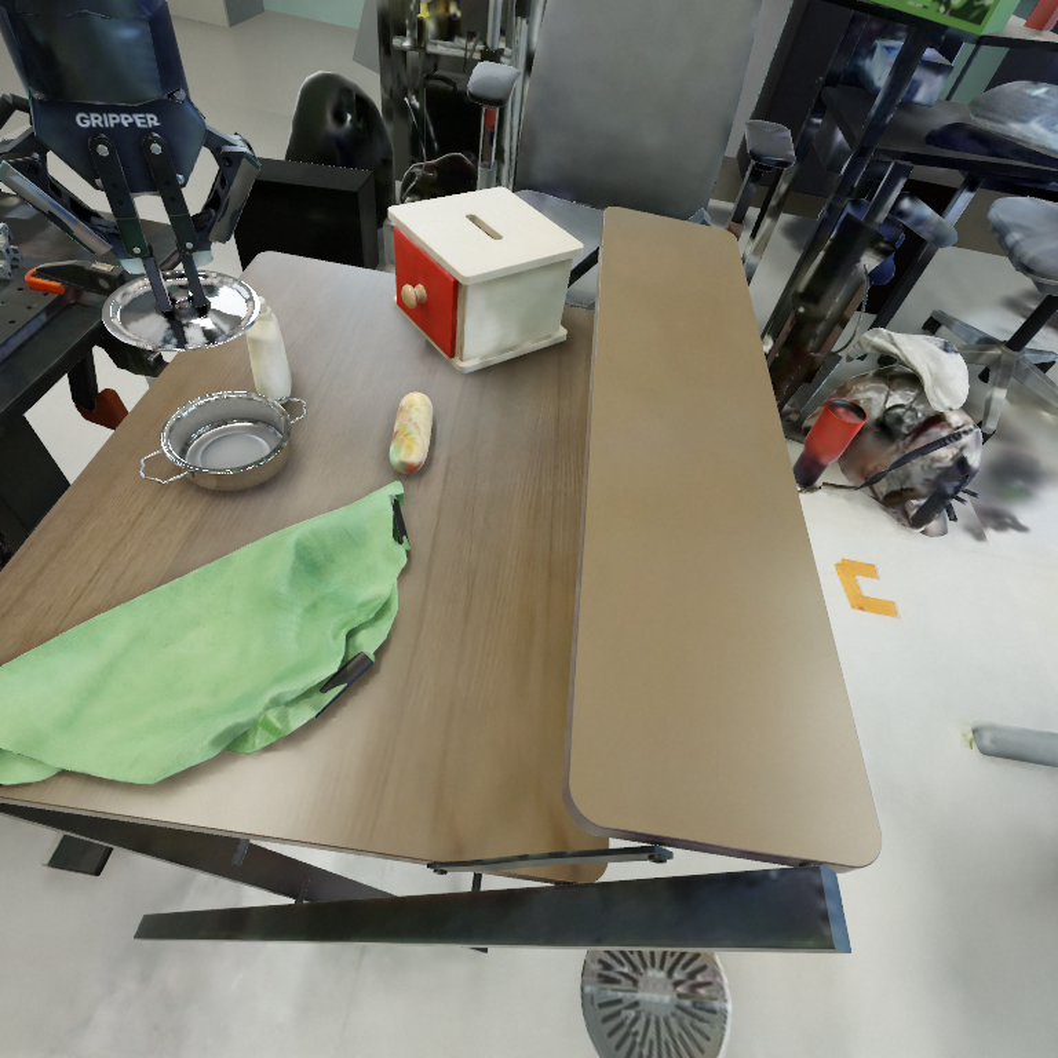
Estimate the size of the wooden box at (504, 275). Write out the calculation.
True span ≈ 18.6 cm
Edge pixels: (396, 295), (571, 263)
Span in the image = √((571 − 396)² + (295 − 263)²) = 178 px
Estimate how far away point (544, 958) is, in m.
0.919
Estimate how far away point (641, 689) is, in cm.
30.5
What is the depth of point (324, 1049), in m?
0.823
